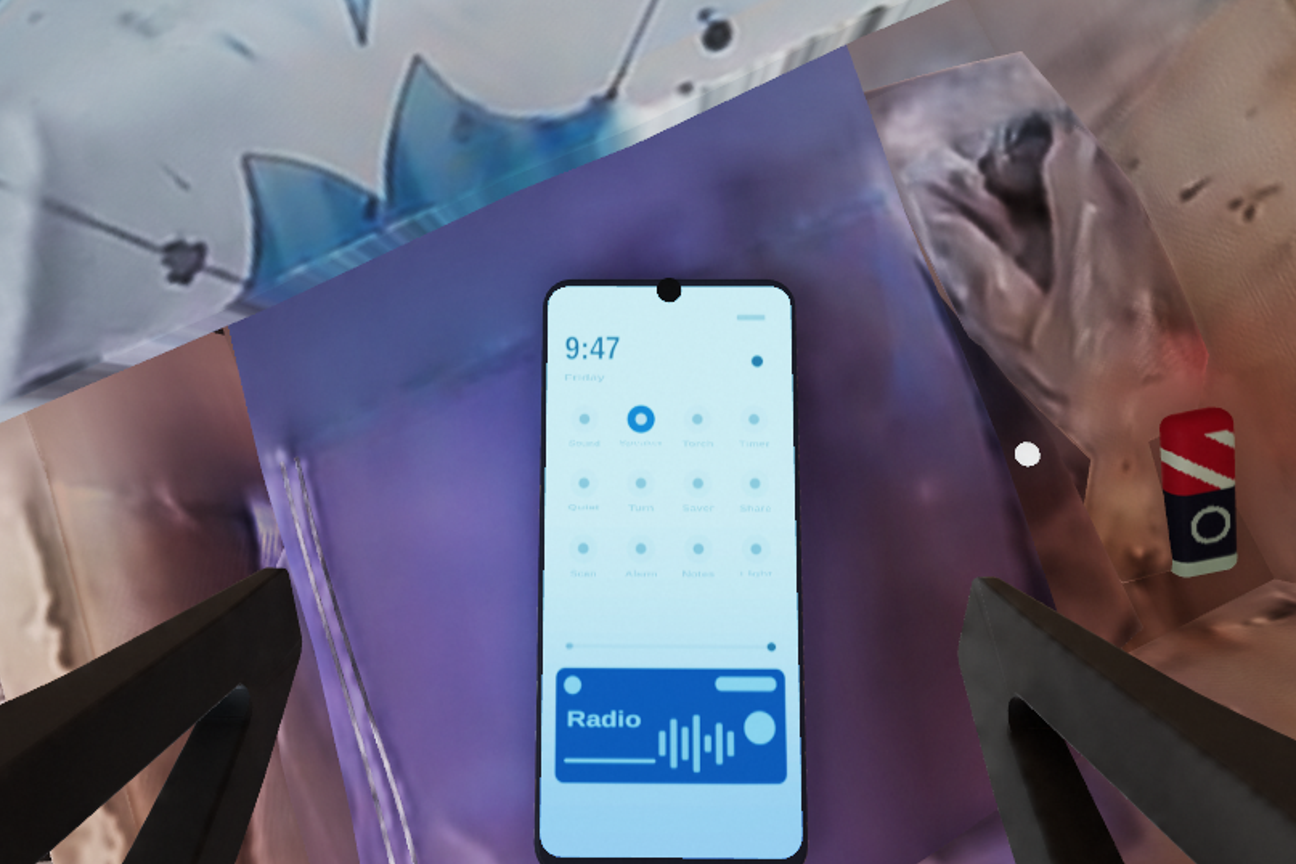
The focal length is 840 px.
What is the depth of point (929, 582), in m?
0.241
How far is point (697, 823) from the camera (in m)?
0.218
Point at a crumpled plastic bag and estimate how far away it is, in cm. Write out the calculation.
Pixel: (1046, 206)
Opposite edges: (984, 348), (1165, 255)
Size in the image = sqrt((1165 - 984)^2 + (348 - 255)^2) = 203 px
Actual size ≈ 6.4 cm
Distance = focal length * actual size / size in the image = 840 * 6.4 / 203 = 26.5 cm
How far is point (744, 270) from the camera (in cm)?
24.6
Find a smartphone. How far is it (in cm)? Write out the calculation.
Pixel: (623, 468)
Opposite edges: (537, 578), (800, 578)
Size in the image = 800 - 537 = 263 px
Actual size ≈ 7.1 cm
Distance = focal length * actual size / size in the image = 840 * 7.1 / 263 = 22.7 cm
